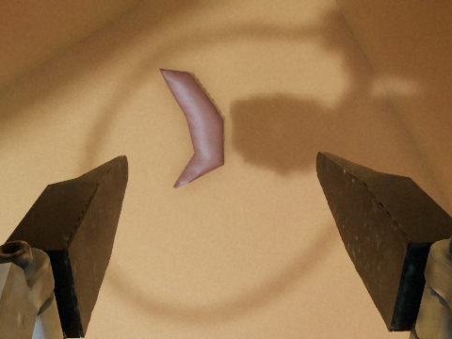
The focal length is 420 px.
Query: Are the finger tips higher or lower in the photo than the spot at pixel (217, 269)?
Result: Higher.
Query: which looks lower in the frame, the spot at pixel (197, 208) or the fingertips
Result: The spot at pixel (197, 208).
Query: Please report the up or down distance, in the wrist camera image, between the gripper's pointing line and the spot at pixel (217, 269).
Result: Down: 10.5 cm.
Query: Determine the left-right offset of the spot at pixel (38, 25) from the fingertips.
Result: Left: 7.9 cm.
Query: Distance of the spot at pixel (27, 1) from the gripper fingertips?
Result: 10.3 cm.
